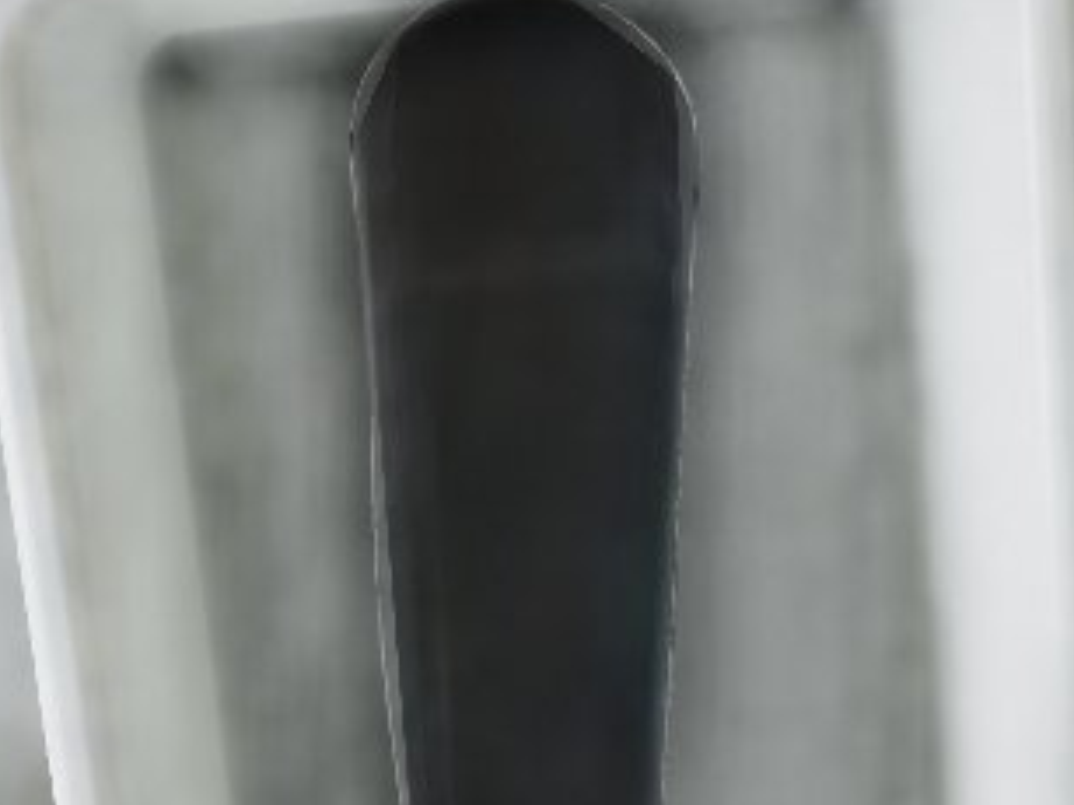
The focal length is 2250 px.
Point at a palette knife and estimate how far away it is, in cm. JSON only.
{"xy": [481, 169], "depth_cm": 22.0}
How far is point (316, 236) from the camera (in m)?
0.242
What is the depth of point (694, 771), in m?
0.253
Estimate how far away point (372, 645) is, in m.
0.251
